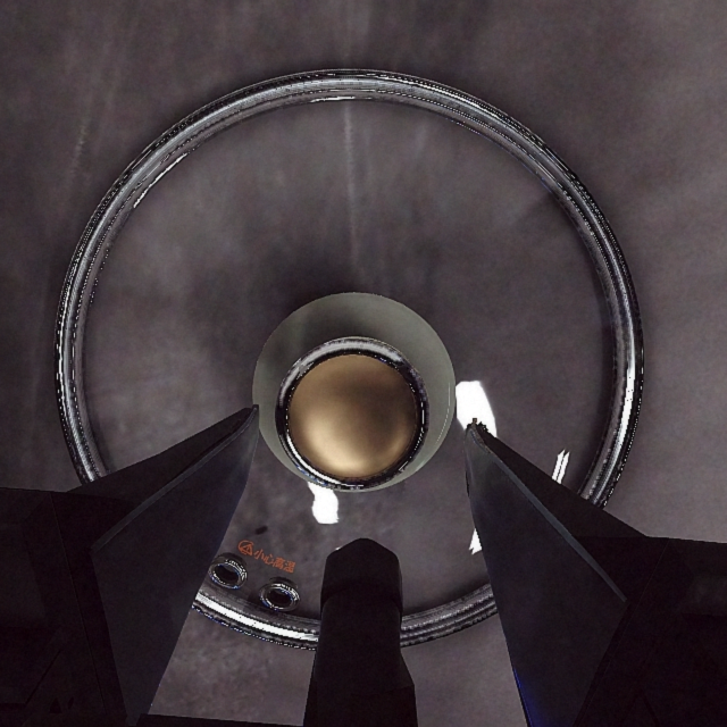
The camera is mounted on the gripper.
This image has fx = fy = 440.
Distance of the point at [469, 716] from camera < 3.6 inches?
No

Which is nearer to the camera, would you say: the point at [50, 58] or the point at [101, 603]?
point at [101, 603]

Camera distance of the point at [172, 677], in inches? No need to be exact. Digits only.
8

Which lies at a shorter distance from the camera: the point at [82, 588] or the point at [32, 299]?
point at [82, 588]

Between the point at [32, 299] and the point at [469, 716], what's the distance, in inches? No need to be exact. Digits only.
11

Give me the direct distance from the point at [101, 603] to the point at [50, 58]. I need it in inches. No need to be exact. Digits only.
8

